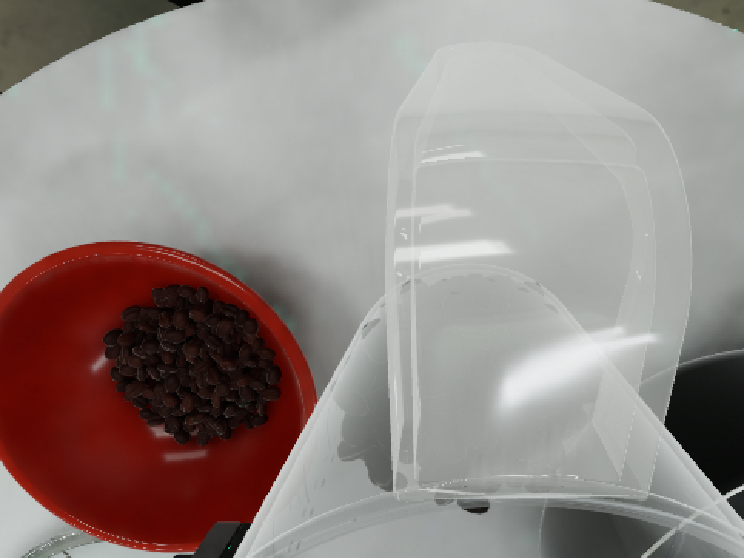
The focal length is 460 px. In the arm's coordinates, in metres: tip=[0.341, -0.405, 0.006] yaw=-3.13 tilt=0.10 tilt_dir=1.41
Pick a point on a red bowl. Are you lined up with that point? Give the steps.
Red bowl: pixel (60, 372)
Going straight down, the gripper lands at: (469, 433)
Error right in the picture ≈ -0.211 m
Error up in the picture ≈ -0.038 m, ignoring height (the point only appears above the landing spot because of the viewpoint)
Picture right, in the arm's axes = (cos(yaw), sin(yaw)) = (cos(-3.13), sin(-3.13)) = (-1.000, -0.012)
Picture up, in the arm's axes = (-sin(yaw), cos(yaw)) = (0.012, -1.000)
Move = error right * picture right + error up * picture up = -0.211 * (-1.000, -0.012) + (-0.038) * (0.012, -1.000) = (0.211, 0.041) m
Target = tip + move = (0.341, -0.405) + (0.211, 0.041) = (0.552, -0.364) m
Distance to move = sqrt(0.211^2 + 0.041^2) = 0.215 m
Lined up (within 0.02 m)? 0.215 >= 0.02, so no
